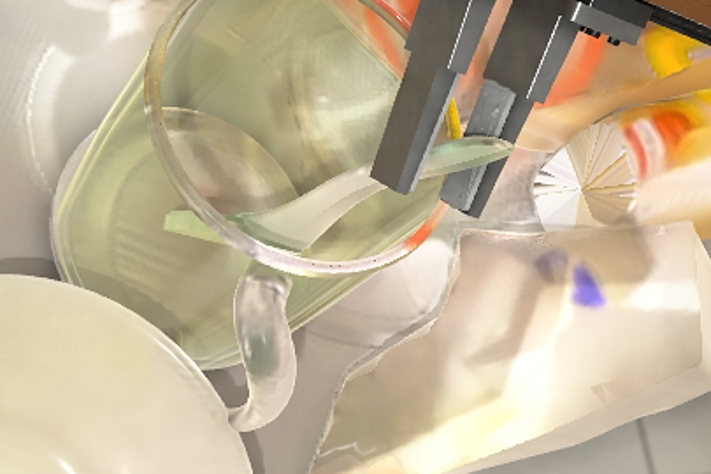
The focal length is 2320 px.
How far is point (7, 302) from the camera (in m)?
0.759
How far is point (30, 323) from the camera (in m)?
0.768
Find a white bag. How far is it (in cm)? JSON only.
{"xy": [522, 336], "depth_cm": 83.8}
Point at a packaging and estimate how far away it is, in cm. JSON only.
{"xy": [632, 157], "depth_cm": 86.5}
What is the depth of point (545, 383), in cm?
83.1
